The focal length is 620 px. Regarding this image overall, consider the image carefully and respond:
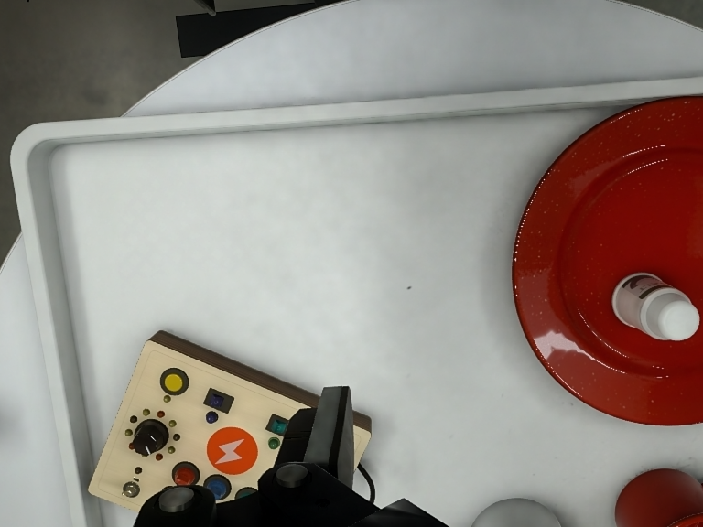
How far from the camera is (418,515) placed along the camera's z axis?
0.288ft

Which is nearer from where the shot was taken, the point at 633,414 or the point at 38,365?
the point at 633,414

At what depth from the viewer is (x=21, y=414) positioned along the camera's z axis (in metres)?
0.544

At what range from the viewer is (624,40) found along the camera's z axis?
475 millimetres

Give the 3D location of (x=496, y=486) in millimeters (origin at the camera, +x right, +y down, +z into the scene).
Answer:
(125, 192, 536)

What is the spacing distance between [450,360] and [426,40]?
0.842 feet

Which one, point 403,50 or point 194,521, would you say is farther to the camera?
point 403,50

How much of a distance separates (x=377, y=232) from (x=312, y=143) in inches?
3.45

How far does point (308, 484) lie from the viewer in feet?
0.346

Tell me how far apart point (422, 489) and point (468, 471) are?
0.139ft

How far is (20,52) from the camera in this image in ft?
3.963

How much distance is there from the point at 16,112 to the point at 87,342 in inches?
35.39

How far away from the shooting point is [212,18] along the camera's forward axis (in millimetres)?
1118

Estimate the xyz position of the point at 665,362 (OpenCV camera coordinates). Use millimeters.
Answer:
(259, 82, 508)

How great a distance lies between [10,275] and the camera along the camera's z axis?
0.523 meters

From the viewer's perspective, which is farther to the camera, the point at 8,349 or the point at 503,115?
the point at 8,349

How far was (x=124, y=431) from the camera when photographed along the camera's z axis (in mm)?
507
